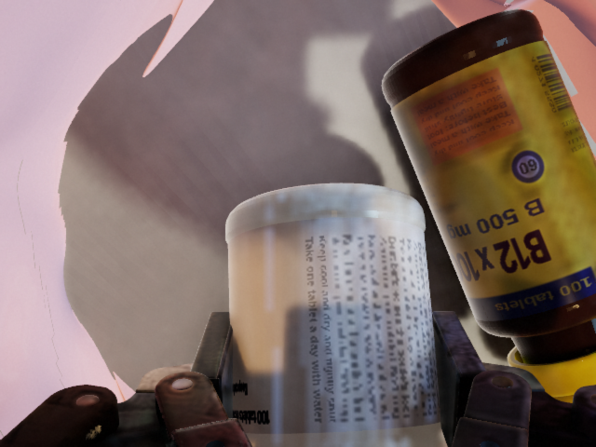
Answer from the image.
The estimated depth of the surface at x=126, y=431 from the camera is 13cm.
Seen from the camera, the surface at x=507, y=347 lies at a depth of 22cm.
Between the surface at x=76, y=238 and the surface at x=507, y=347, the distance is 15cm.
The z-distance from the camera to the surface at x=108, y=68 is 22cm.
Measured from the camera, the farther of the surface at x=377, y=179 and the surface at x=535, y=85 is the surface at x=377, y=179.
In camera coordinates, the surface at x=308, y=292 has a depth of 15cm.
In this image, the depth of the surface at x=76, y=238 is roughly 22cm.
